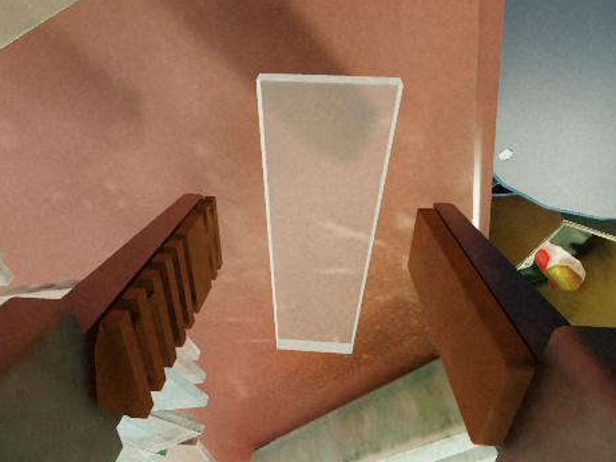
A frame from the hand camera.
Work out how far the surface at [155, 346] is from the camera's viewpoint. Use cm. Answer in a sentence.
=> Relative to the camera, the surface at [155, 346] sits at a depth of 4.6 cm.
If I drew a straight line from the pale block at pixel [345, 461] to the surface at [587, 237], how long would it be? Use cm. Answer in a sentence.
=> Between the pale block at pixel [345, 461] and the surface at [587, 237], the distance is 72.4 cm.
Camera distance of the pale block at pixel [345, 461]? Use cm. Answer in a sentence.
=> From the lens, the pale block at pixel [345, 461] is about 14.6 cm away.
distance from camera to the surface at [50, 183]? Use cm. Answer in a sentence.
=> In this image, the depth of the surface at [50, 183] is roughly 8.9 cm.
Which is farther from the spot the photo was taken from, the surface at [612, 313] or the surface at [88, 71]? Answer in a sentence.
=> Out of the surface at [612, 313] and the surface at [88, 71], the one further from the camera is the surface at [612, 313].
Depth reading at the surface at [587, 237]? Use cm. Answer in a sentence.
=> The surface at [587, 237] has a depth from the camera of 65.9 cm.
